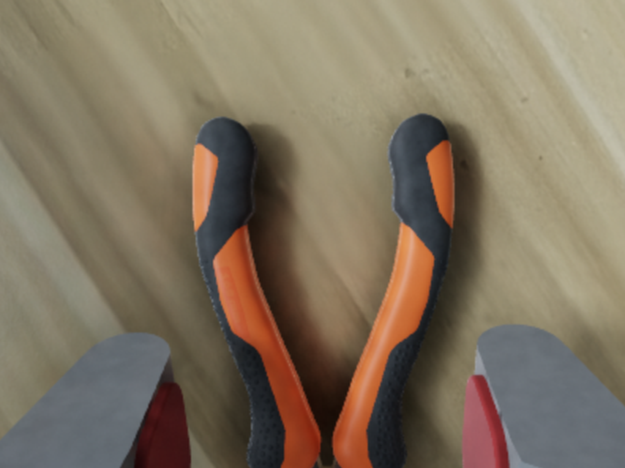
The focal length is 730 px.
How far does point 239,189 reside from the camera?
185mm

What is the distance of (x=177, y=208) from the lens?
202mm

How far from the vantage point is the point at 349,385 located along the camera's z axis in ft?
0.665

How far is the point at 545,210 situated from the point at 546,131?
2.2 centimetres

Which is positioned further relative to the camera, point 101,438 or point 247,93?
point 247,93

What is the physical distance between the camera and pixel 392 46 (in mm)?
198

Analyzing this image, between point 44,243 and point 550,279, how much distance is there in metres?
0.140

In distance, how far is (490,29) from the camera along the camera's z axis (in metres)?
0.197

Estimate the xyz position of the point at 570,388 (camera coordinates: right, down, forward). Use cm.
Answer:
(5.2, 3.1, 14.4)

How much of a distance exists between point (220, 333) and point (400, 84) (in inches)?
3.34

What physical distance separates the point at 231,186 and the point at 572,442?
0.327 ft

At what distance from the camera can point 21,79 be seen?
0.202 meters

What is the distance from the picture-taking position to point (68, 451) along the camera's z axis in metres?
0.134

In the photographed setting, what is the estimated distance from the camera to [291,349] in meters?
0.203

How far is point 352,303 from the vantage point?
202 millimetres

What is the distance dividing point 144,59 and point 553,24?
112 mm

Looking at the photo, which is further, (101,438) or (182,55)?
(182,55)

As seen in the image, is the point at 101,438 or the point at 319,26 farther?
the point at 319,26

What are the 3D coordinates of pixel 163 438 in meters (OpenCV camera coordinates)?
(-0.030, 0.041, 0.146)

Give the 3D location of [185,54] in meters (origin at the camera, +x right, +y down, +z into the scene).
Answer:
(-0.035, -0.049, 0.200)

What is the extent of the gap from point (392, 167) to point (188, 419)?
9.0 cm
